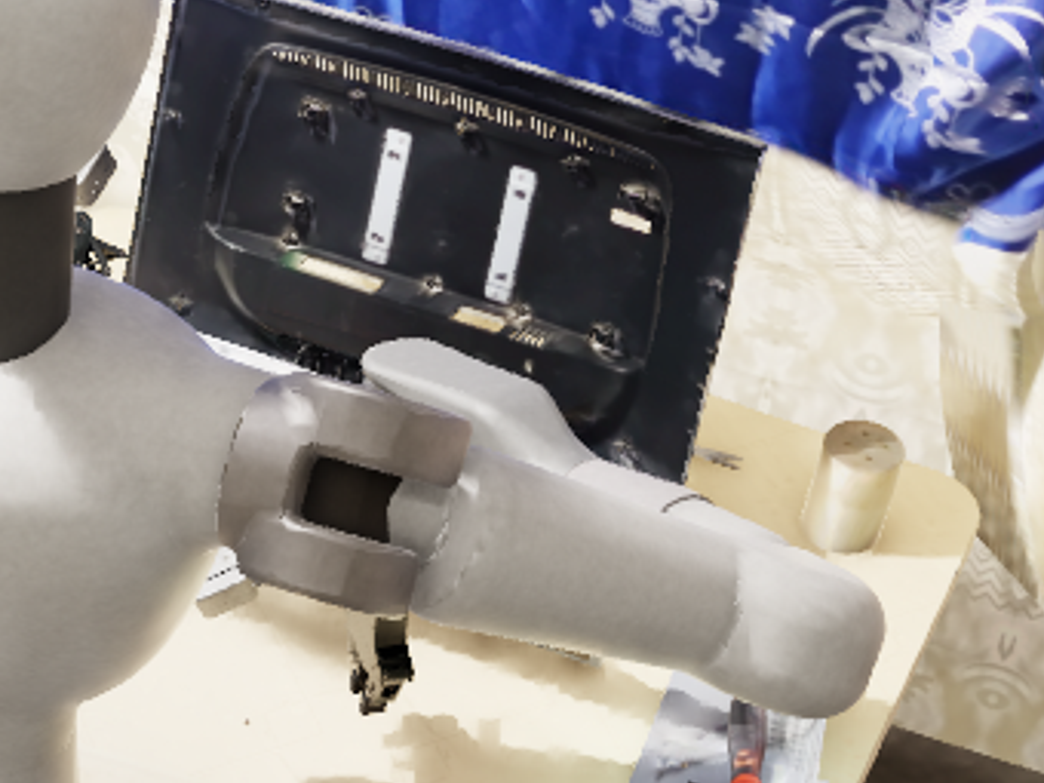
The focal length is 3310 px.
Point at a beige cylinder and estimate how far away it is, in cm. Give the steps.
Position in the image: (836, 492)
Endpoints: (831, 552), (872, 421)
Span in the image = √((872 − 831)² + (552 − 421)²) = 137 px
Physical span ≈ 10.8 cm
Distance from the camera = focal length × physical span / span in the image = 3310 × 10.8 / 137 = 260.9 cm
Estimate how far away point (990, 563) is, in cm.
289.7
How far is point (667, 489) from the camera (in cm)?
201.3
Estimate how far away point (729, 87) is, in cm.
250.1
